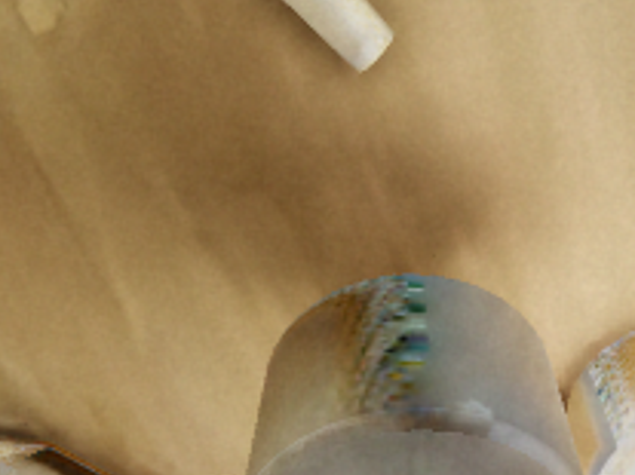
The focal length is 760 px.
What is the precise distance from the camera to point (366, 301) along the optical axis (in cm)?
12.6

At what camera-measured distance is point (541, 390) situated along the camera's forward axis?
11.4cm

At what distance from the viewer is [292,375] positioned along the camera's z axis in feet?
0.395

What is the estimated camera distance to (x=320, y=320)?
128mm

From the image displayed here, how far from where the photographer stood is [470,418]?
100mm

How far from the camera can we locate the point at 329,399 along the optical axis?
10.7 centimetres

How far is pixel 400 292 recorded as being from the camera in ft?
0.414

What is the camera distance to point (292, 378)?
0.392 ft

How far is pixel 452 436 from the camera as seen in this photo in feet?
0.326
